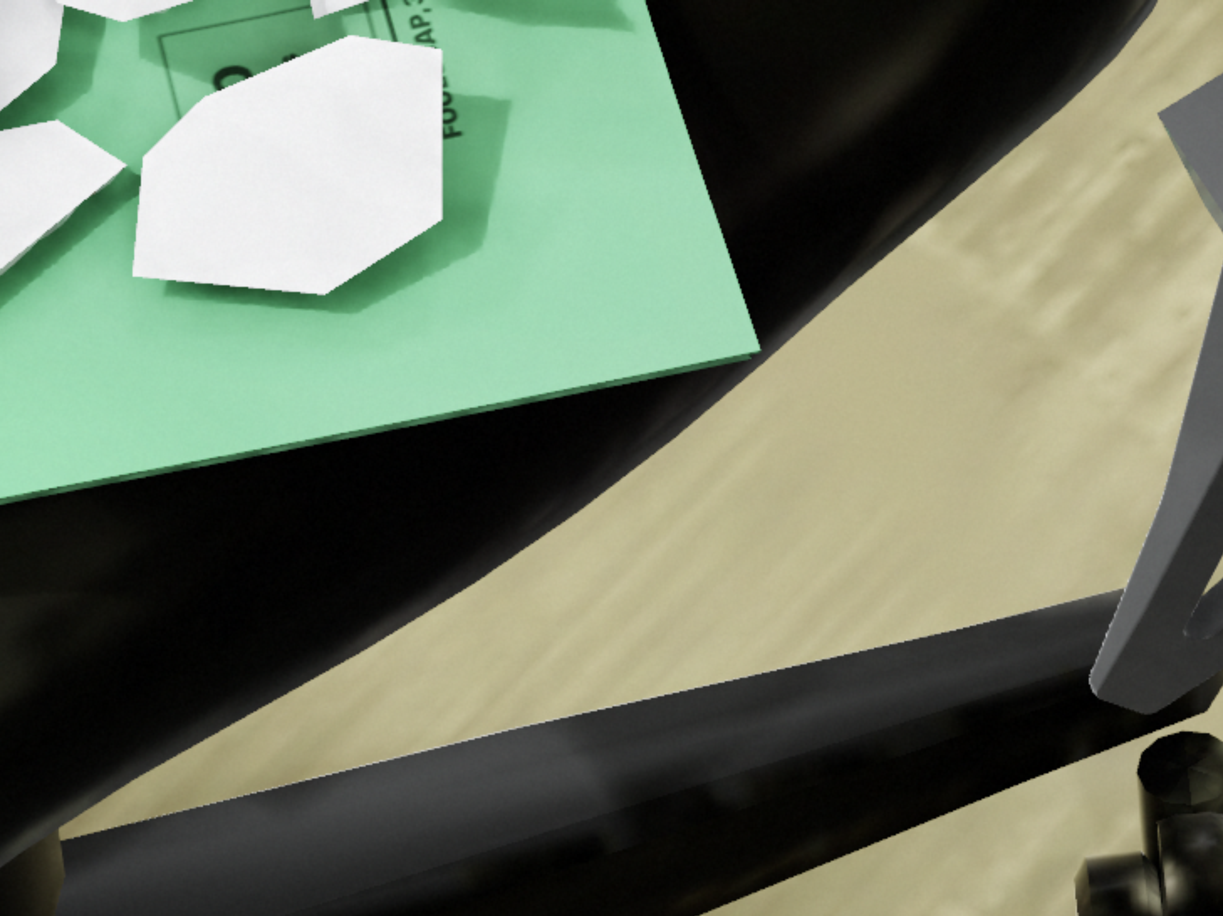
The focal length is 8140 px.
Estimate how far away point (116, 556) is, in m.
1.221
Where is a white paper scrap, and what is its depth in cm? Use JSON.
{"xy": [240, 202], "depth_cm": 121.8}
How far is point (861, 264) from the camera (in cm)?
130.2
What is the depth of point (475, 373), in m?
1.207
